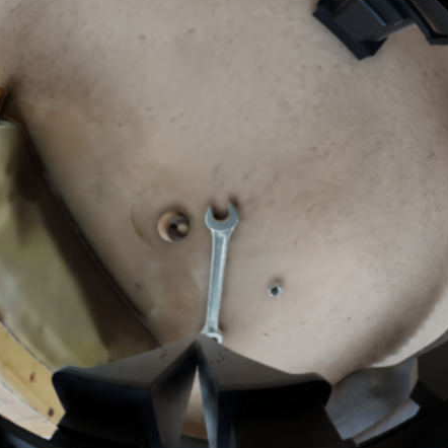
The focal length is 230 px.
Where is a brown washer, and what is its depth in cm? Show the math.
Location: (163, 223)
Opposite edges: (163, 215), (185, 237)
Apparent size = sqrt((185 - 163)^2 + (237 - 215)^2) = 31 px
Real size: about 2.5 cm
Distance = focal length * real size / apparent size = 230 * 2.5 / 31 = 18.5 cm
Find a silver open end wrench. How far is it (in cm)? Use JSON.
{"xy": [217, 266], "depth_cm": 19.3}
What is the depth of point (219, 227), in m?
0.179
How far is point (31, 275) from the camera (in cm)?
12.0
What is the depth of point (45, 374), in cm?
20.6
